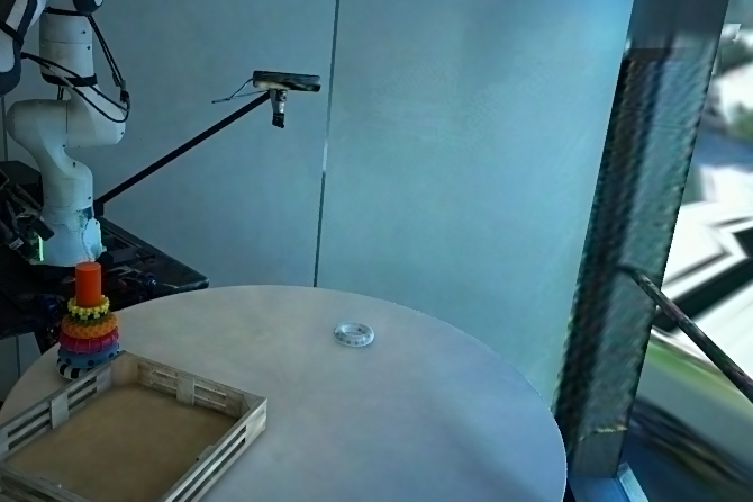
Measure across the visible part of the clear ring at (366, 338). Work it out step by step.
Actual size ≈ 8.2 cm
Edges: (333, 333), (373, 333)
Size in pixels = 373 - 333 = 40 px
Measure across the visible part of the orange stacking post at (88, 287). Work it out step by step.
Actual size ≈ 7.8 cm
Edges: (88, 261), (88, 308)
Size in pixels = 308 - 261 = 47 px
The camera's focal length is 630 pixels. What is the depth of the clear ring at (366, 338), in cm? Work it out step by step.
Depth = focal length · actual size / size in pixels = 630 · 8.2 / 40 = 129.2 cm
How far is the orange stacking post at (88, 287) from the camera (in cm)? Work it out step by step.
Depth = focal length · actual size / size in pixels = 630 · 7.8 / 47 = 104.6 cm
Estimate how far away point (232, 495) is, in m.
0.848
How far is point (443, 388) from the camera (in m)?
1.151
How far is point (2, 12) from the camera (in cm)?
101.1
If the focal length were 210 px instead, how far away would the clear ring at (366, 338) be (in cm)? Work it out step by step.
Depth = focal length · actual size / size in pixels = 210 · 8.2 / 40 = 43.0 cm
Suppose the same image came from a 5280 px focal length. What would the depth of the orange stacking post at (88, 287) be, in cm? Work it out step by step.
Depth = focal length · actual size / size in pixels = 5280 · 7.8 / 47 = 876.3 cm
